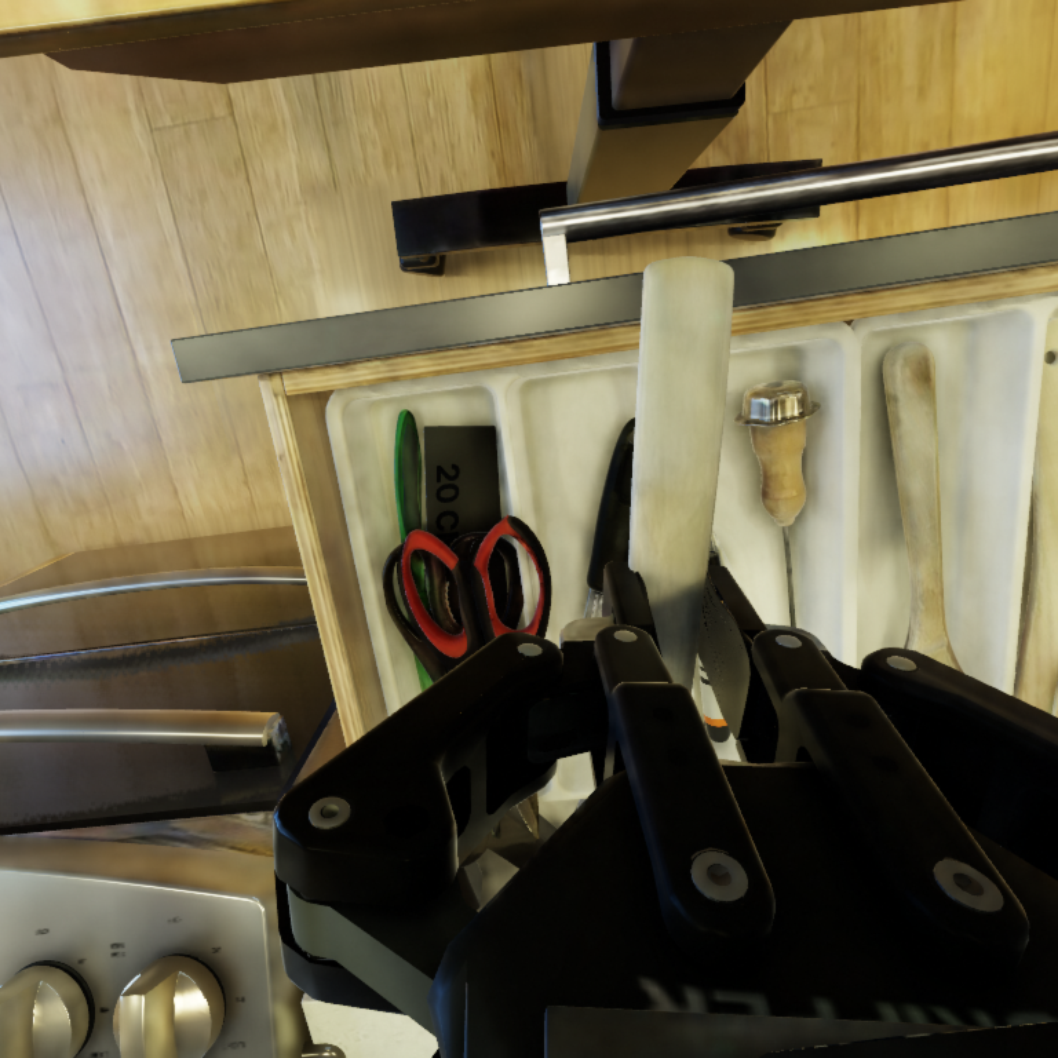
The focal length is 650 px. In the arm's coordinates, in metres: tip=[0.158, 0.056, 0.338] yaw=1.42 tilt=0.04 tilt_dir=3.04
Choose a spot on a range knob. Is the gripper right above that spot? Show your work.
Range knob: at (181, 993)
Going straight down, the gripper lands at: (593, 448)
Offset right in the image ≈ -0.194 m
Offset up in the image ≈ -0.234 m
Image right, in the arm's axes = (cos(yaw), sin(yaw)) = (cos(1.42), sin(1.42)) = (0.150, 0.989)
Image up, in the arm's axes = (-sin(yaw), cos(yaw)) = (-0.989, 0.150)
Move = offset right × image right + offset up × image up = -0.194 × (0.150, 0.989) + (-0.234) × (-0.989, 0.150) = (0.202, -0.227) m
Target = tip + move = (0.158, 0.056) + (0.202, -0.227) = (0.360, -0.171) m
Distance to move = √(0.202² + (-0.227)²) = 0.304 m
Lined up (within 0.02 m)? 0.304 ≥ 0.02, so no
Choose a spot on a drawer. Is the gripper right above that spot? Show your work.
Drawer: at (298, 400)
Going straight down, the gripper lands at: (593, 448)
Offset right in the image ≈ -0.158 m
Offset up in the image ≈ 0.032 m
Image right, in the arm's axes = (cos(yaw), sin(yaw)) = (cos(1.42), sin(1.42)) = (0.150, 0.989)
Image up, in the arm's axes = (-sin(yaw), cos(yaw)) = (-0.989, 0.150)
Move = offset right × image right + offset up × image up = -0.158 × (0.150, 0.989) + 0.032 × (-0.989, 0.150) = (-0.055, -0.151) m
Target = tip + move = (0.158, 0.056) + (-0.055, -0.151) = (0.103, -0.095) m
Distance to move = √((-0.055)² + (-0.151)²) = 0.161 m
Lined up (within 0.02 m)? 0.161 ≥ 0.02, so no
